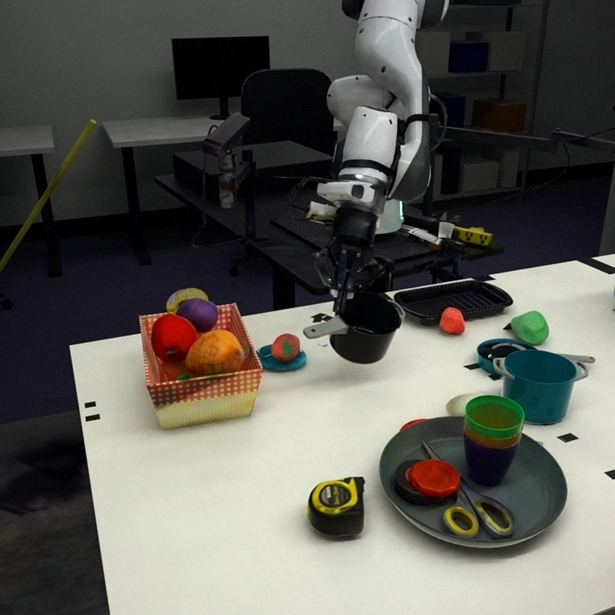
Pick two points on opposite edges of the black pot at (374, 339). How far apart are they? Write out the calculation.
True size ≈ 12.9 cm
Edges: (338, 354), (369, 291)
Size in the image = sqrt((369 - 338)^2 + (354 - 291)^2) = 70 px
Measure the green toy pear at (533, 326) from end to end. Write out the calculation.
True size ≈ 7.6 cm
Edges: (514, 317), (548, 334)
Size in the image = sqrt((548 - 514)^2 + (334 - 317)^2) = 38 px
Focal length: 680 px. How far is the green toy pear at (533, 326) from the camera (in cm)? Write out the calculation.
Distance from the camera = focal length * true size / size in the image = 680 * 7.6 / 38 = 136.0 cm
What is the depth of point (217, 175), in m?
2.177
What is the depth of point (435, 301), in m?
1.545
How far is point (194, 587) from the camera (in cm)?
80.1
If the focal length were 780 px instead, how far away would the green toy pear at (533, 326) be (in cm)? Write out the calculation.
Distance from the camera = focal length * true size / size in the image = 780 * 7.6 / 38 = 156.0 cm
